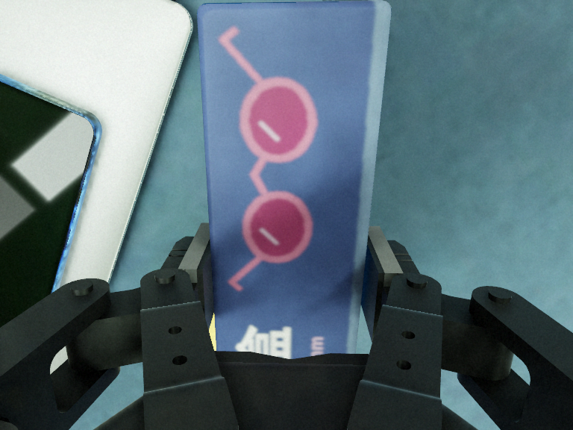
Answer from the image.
Measure pixel (245,16) to the dark blue long box at (306,169), straight line. Reply in plain English.
Looks like 41 mm.
So how far away from us is the dark blue long box at (306,169) in this picture? Reply in plain English.
I'd estimate 122 mm.
What distance separates pixel (418,281) from pixel (13,315)? Reply in plain English.
258 mm or so.
What distance separates pixel (13,315) from the camera? Reply in plain English.
About 273 mm.
What is the depth value of pixel (132,298)? Reply in plain English.
114 mm or so.
Along the viewing direction, how far away is pixel (245,16)? Reply in plain English.
It's roughly 109 mm from the lens.
